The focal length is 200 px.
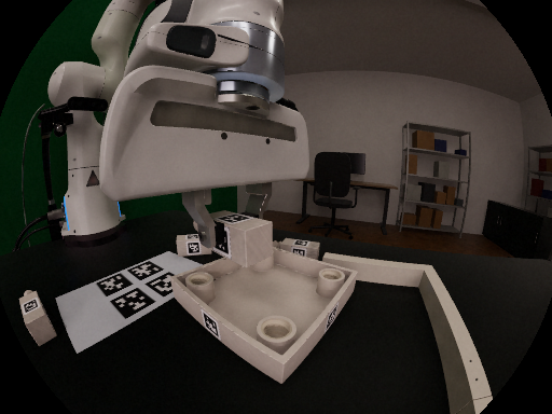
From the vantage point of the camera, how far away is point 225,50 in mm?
93

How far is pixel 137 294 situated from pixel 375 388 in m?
0.275

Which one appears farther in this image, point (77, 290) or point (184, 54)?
point (77, 290)

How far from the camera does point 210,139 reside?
12.0cm

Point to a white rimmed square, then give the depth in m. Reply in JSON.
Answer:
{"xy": [261, 304], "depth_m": 0.204}

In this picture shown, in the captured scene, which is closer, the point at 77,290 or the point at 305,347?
the point at 305,347

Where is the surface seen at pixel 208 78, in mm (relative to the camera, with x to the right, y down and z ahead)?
(-40, -77, 97)

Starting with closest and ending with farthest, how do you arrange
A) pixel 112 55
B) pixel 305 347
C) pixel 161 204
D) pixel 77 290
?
pixel 305 347, pixel 77 290, pixel 112 55, pixel 161 204

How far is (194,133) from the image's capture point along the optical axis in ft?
0.360

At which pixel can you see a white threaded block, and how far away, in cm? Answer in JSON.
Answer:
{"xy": [258, 234], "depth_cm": 14.6}

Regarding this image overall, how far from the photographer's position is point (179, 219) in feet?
1.835

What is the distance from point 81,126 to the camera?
0.807 feet

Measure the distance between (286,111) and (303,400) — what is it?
0.244 metres

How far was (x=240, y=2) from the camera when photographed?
9.4cm

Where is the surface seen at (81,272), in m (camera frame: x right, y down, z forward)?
(-0.320, 0.107, 0.204)

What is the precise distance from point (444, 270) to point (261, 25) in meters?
0.429

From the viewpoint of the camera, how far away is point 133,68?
0.251 feet

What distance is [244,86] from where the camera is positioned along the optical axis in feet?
0.392

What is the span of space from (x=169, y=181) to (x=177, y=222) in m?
0.482
